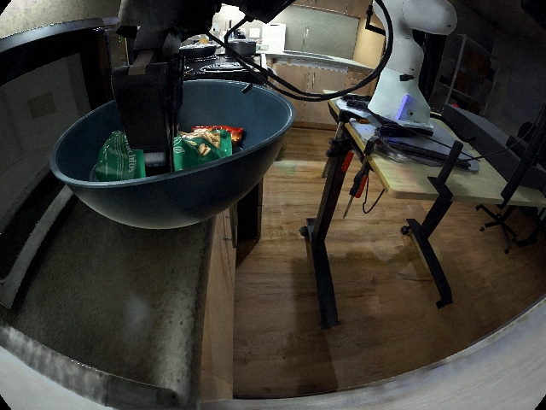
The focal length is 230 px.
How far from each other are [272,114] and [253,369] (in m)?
0.985

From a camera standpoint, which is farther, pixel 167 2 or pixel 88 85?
pixel 88 85

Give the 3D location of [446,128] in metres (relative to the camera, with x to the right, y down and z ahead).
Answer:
(0.737, -0.324, 0.739)

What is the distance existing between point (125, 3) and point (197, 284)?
249 mm

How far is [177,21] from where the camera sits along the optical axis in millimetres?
97

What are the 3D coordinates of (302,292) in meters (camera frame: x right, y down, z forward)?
(0.152, 0.452, 1.118)

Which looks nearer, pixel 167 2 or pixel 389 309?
pixel 167 2

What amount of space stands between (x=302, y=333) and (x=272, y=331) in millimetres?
141

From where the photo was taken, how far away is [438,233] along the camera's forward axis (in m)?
1.482

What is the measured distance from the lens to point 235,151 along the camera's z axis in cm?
34.4

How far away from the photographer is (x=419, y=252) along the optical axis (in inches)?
52.81

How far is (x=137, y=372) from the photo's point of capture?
5.46 inches

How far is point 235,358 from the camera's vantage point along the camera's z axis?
84.4cm

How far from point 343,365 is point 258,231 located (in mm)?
852

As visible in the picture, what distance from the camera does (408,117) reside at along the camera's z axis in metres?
0.541

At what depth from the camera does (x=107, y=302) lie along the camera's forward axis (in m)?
0.182

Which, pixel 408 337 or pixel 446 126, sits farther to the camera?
pixel 408 337
